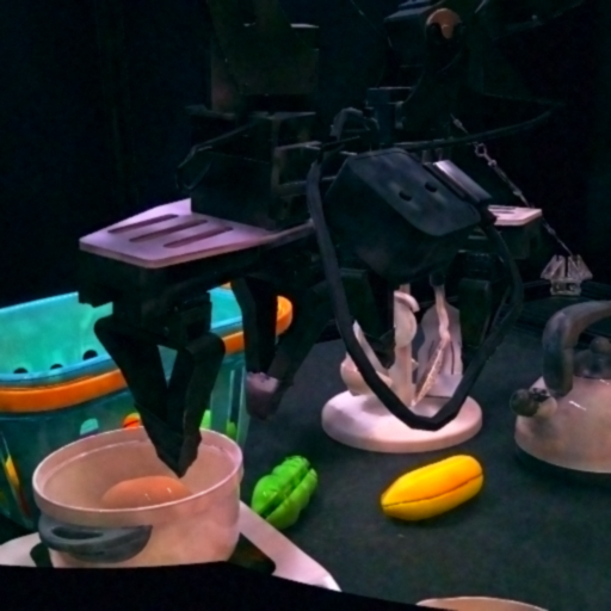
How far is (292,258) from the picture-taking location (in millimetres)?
440

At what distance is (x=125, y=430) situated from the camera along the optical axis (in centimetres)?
56.4

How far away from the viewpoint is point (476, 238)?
1.909ft

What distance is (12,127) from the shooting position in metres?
0.87

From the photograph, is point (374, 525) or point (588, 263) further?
point (588, 263)

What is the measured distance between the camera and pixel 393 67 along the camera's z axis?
60.7cm

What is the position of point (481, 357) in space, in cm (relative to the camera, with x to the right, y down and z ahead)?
(6.5, 1.9, 33.9)

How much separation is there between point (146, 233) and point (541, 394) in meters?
0.39

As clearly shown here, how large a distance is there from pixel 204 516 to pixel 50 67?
0.56m

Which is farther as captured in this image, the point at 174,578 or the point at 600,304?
the point at 600,304

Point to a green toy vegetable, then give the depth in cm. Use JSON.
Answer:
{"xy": [279, 519], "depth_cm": 60.8}

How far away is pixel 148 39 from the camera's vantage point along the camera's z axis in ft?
3.02

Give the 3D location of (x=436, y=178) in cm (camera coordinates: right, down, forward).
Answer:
(5.2, -5.1, 36.5)

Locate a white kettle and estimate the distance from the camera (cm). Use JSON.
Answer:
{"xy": [576, 405], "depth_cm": 66.8}

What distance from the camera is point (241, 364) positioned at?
679mm

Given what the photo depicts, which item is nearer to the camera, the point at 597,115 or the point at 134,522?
the point at 134,522

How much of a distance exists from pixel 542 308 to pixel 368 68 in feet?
1.23

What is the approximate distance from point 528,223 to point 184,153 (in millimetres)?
484

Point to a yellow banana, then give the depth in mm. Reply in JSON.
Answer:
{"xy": [458, 471], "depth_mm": 626}

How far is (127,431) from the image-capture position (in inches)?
22.24
